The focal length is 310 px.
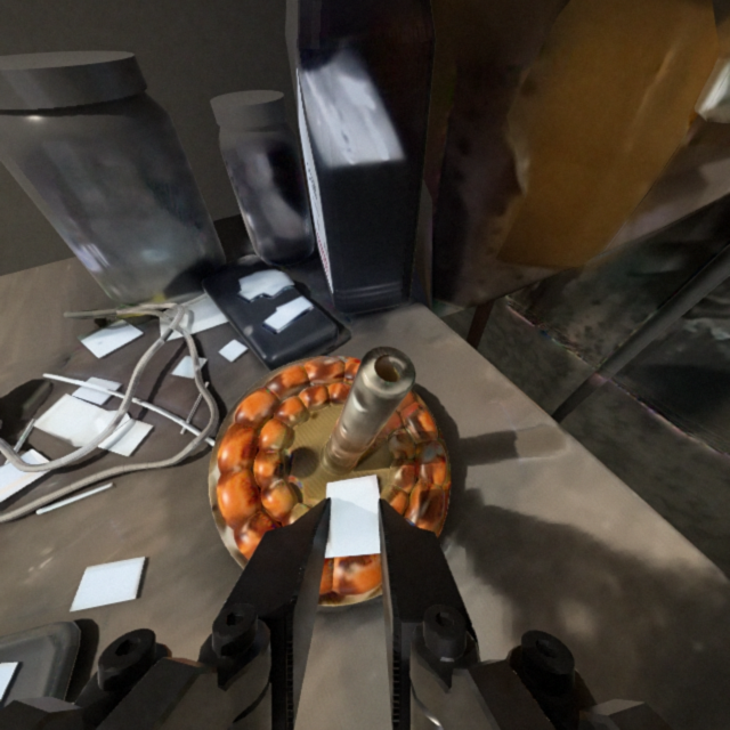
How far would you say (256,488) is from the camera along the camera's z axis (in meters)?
0.146

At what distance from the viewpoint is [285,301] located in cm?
27.4

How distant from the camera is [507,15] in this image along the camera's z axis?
0.189 meters

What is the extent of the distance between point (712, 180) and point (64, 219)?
2.985 ft

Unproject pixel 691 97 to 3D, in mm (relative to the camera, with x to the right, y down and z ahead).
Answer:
(340, -278, 318)

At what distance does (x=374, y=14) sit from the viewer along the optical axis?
0.482ft

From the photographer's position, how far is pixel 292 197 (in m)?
0.292

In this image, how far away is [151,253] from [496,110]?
0.295m

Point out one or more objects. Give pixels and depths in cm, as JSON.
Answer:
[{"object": "white rectangular slip", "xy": [107, 342], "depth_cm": 27.0}, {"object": "grey looped cord", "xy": [132, 388], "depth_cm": 22.2}, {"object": "small dusty jar", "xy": [267, 217], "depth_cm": 29.4}, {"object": "big dusty jar", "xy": [91, 162], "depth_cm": 20.2}, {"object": "black plastic case", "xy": [293, 342], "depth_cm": 24.1}, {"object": "tall black container", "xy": [354, 63], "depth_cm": 15.6}]

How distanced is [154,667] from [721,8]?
1.494ft

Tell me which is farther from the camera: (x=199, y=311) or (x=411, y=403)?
(x=199, y=311)

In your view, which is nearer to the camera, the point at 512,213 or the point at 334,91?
the point at 334,91

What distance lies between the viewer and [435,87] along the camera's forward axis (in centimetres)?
19.6

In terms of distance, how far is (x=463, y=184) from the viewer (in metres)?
0.259

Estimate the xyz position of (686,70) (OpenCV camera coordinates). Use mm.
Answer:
(299, -275, 285)

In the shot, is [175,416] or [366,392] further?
[175,416]

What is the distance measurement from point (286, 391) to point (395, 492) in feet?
0.263

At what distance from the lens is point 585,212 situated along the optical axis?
0.361 metres
